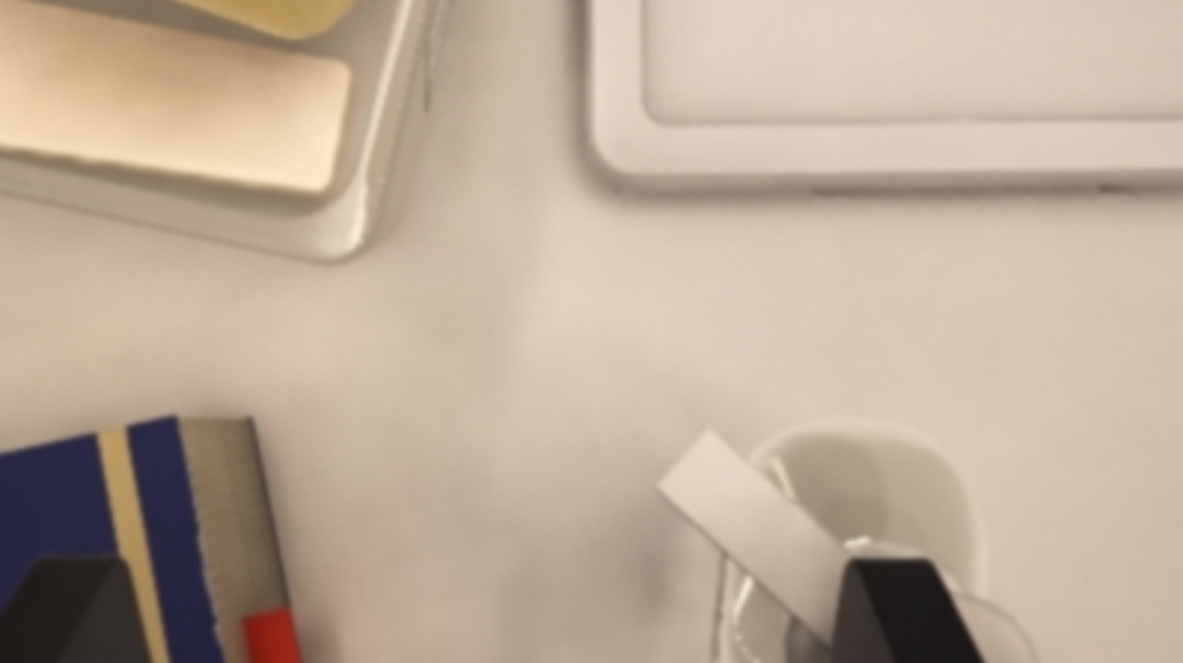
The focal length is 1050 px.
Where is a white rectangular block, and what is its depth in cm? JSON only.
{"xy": [129, 105], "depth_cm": 27.6}
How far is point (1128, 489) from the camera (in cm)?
27.7
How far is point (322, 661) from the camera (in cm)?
27.6
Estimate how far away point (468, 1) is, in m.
0.29
